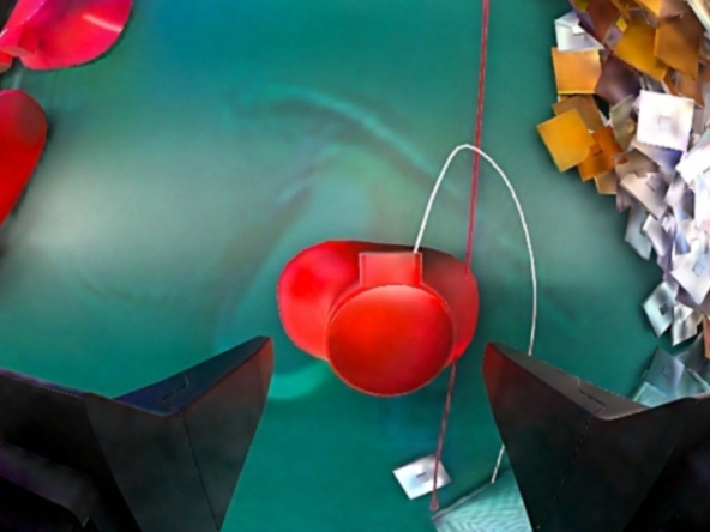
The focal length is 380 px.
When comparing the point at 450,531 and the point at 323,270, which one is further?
the point at 450,531

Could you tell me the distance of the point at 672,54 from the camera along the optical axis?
0.292ft

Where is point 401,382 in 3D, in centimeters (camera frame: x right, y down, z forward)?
(1.5, 3.7, 11.7)

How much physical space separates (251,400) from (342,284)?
2.29 inches

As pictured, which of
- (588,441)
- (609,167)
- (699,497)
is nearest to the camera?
(699,497)

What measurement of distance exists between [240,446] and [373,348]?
5.1cm

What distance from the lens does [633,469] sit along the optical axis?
0.04 metres

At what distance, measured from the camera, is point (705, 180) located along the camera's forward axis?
100 millimetres

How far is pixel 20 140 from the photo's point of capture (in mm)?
129

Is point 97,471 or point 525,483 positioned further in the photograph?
point 525,483

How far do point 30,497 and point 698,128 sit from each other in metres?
0.23

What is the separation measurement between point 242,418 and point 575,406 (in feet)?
0.24

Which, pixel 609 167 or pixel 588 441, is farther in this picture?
pixel 609 167

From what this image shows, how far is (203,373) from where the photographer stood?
7.5cm

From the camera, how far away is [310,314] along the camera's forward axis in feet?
0.47

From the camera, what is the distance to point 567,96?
0.14 meters

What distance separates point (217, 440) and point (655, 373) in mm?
207

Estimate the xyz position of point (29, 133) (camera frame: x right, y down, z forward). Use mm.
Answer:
(-159, -66, 131)

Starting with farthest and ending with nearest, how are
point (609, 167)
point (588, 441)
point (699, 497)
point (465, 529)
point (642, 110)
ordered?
point (465, 529) > point (609, 167) > point (642, 110) > point (588, 441) > point (699, 497)

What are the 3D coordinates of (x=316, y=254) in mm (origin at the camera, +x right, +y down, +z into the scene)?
(-15, -4, 149)

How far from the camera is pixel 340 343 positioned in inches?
4.53

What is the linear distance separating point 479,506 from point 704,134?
0.20m

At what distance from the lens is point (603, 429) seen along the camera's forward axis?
0.05m
